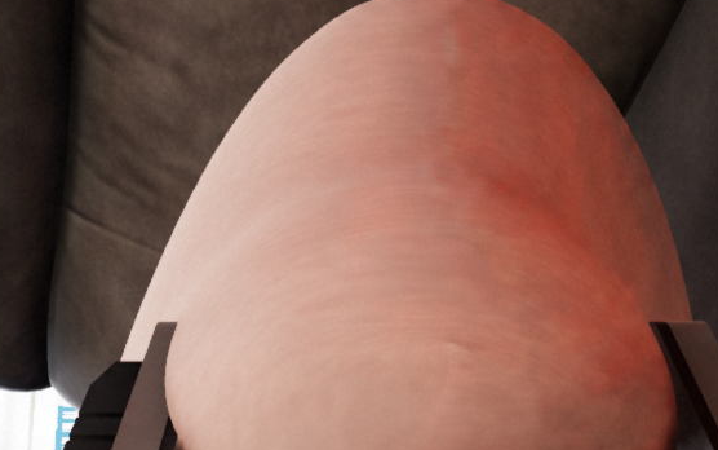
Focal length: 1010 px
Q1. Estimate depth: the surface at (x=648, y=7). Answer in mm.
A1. Approximately 491 mm

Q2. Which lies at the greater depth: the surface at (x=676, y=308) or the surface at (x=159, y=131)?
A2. The surface at (x=159, y=131)

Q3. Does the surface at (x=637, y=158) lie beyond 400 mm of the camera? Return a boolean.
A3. False

